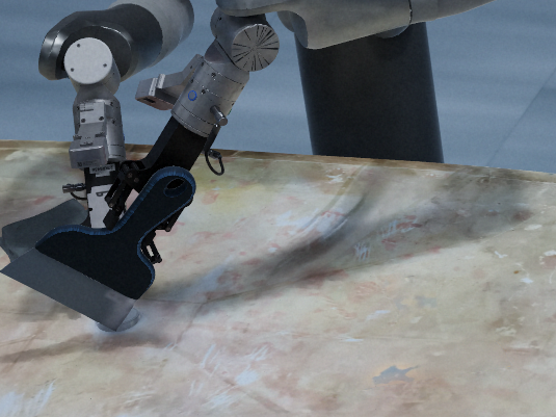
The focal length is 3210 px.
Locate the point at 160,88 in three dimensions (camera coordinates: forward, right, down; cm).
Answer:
(368.7, -13.5, -13.7)

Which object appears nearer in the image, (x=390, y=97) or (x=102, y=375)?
(x=102, y=375)

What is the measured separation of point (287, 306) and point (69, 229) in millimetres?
283

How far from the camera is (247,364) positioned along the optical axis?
11.955 feet

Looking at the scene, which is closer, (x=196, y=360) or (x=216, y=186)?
(x=196, y=360)

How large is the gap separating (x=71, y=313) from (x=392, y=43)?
57.0 centimetres

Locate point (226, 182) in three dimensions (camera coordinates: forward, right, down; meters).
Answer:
(4.014, -0.065, -0.032)

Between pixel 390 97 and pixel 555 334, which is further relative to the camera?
pixel 390 97

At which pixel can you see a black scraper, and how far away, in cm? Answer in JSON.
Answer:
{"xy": [117, 276], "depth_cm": 368.8}

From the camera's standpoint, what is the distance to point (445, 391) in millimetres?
3538

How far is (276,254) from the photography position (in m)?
3.845

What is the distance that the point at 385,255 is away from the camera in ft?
12.491

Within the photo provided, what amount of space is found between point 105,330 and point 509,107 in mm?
1949

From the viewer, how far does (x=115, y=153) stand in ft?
12.436

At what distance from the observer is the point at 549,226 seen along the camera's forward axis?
3.811 meters

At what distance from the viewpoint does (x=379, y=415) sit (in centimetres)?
351.6

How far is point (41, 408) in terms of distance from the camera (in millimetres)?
3627

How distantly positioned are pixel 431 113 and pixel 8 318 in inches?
26.30
